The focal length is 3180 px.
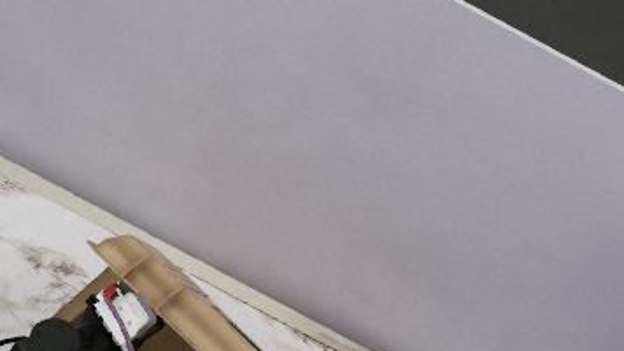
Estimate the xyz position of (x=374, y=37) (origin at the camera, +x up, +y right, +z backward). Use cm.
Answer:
(14.9, 6.7, -345.4)

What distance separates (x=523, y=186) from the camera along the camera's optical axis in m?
3.57

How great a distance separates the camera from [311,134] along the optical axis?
371.9 cm

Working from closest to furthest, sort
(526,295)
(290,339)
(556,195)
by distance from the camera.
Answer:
(556,195) < (526,295) < (290,339)

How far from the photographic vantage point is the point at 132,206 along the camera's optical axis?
4.13 metres

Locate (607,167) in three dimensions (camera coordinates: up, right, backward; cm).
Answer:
(0.9, 31.8, -344.0)

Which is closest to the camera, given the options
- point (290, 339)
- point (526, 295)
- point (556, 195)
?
point (556, 195)

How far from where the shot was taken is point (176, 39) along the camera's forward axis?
3.69m

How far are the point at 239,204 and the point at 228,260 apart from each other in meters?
0.17

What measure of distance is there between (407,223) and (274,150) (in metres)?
0.18

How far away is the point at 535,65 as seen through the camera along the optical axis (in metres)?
3.33

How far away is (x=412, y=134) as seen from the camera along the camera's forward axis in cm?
359.6

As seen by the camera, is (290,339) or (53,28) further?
(290,339)

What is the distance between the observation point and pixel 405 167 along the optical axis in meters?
3.67

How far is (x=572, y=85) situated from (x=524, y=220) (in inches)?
13.40

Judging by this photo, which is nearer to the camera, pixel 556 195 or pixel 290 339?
pixel 556 195

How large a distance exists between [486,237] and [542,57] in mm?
454

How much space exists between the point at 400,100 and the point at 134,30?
36.3 centimetres

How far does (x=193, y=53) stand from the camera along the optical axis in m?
3.69

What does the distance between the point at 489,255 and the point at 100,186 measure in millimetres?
617

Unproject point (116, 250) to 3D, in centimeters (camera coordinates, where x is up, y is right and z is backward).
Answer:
(-8.7, -22.9, -372.7)

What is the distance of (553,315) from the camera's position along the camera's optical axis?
12.485 ft
